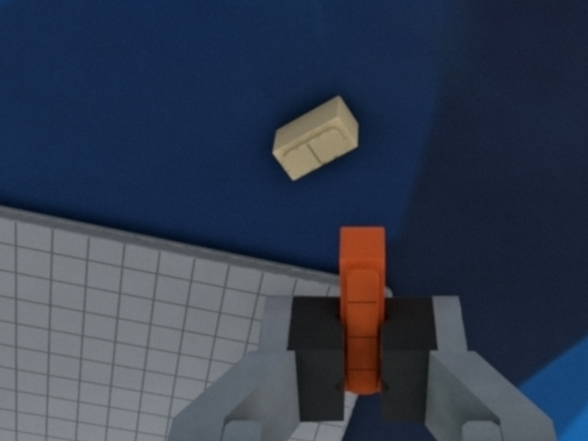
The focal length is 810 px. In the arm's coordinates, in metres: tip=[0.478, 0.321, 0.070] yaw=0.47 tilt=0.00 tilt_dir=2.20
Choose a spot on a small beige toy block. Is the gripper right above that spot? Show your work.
Small beige toy block: pixel (296, 156)
Where the gripper would land: (363, 218)
Gap right in the image ≈ -0.013 m
Gap up in the image ≈ 0.023 m
Image right, in the arm's axes = (cos(yaw), sin(yaw)) = (cos(0.47), sin(0.47)) = (0.892, 0.453)
Image up, in the arm's axes = (-sin(yaw), cos(yaw)) = (-0.453, 0.892)
Move = gap right × image right + gap up × image up = -0.013 × (0.892, 0.453) + 0.023 × (-0.453, 0.892) = (-0.022, 0.015) m
Goal = tip + move = (0.478, 0.321) + (-0.022, 0.015) = (0.456, 0.336) m
Length of the move = √((-0.022)² + 0.015²) = 0.027 m
Lined up (within 0.02 m)? 0.027 ≥ 0.02, so no
